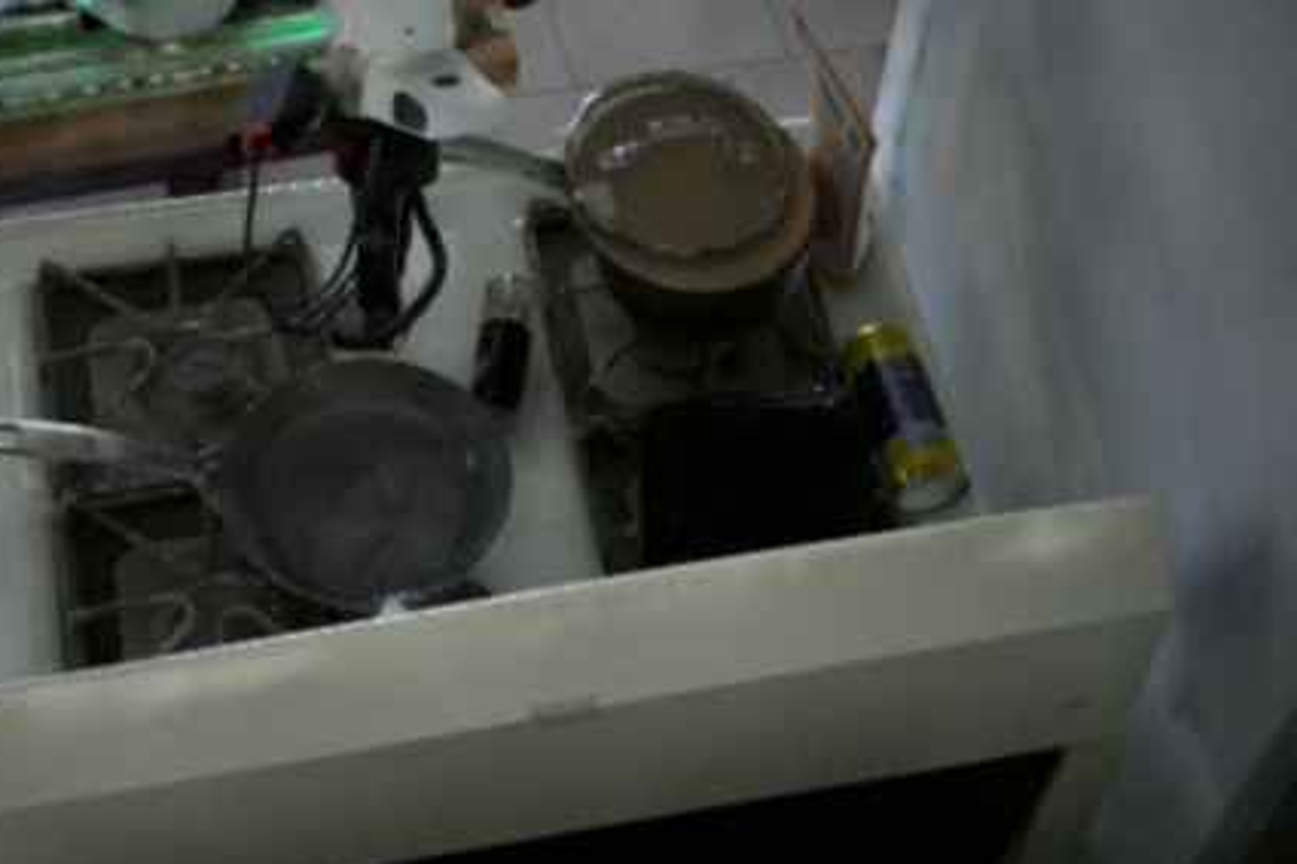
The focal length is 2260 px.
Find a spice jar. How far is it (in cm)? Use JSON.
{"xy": [511, 337], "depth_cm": 170.9}
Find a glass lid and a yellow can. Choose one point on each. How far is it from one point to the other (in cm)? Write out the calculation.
Glass lid: at (627, 151), depth ≈ 165.8 cm
Yellow can: at (917, 456), depth ≈ 163.0 cm
Difference across the image ≈ 30.5 cm
Depth difference = 165.8 - 163.0 = 2.8 cm
Distance = sqrt(difference across the image^2 + depth difference^2) = sqrt(30.5^2 + 2.8^2) = 30.6 cm
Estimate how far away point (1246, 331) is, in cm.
135.0
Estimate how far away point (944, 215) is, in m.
1.87
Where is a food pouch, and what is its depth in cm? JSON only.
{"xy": [843, 148], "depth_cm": 168.8}
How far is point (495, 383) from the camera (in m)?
1.69
